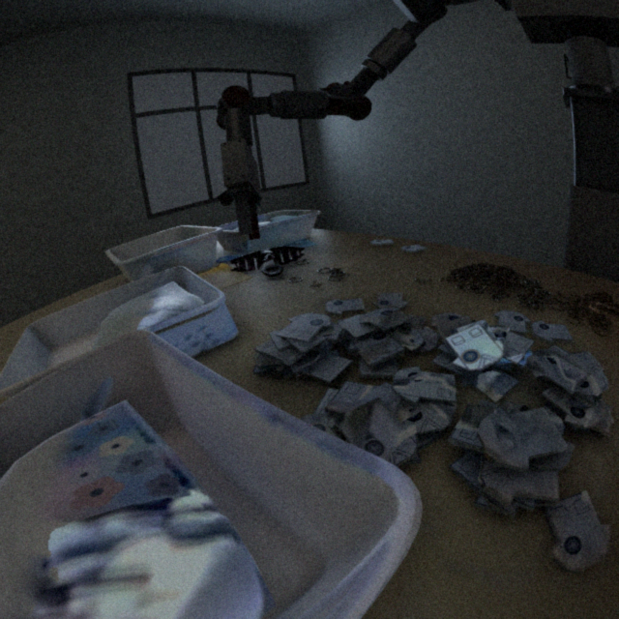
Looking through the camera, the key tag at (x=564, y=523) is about 9.8 cm away.
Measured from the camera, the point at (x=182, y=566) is 7.7 cm away.
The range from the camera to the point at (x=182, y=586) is 7.0 cm.
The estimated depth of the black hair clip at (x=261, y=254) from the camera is 54.1 cm.
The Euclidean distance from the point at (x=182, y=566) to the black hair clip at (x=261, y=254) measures 50.4 cm.
